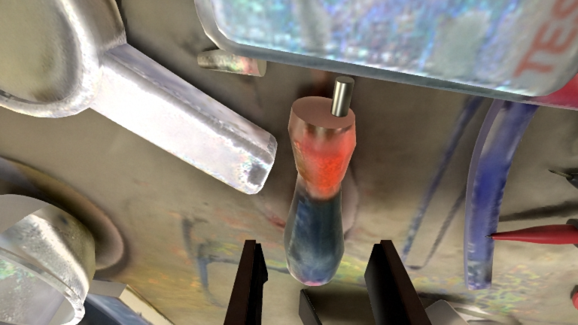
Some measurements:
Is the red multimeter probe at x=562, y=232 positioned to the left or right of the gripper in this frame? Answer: right
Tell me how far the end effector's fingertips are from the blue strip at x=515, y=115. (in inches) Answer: 3.8
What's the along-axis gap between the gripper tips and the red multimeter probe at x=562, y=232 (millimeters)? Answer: 13
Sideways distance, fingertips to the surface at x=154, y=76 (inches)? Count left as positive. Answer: +2.5
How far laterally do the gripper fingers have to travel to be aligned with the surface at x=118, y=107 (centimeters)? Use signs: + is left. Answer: +7.9
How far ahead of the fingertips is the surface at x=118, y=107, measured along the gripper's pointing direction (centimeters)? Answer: 2.8
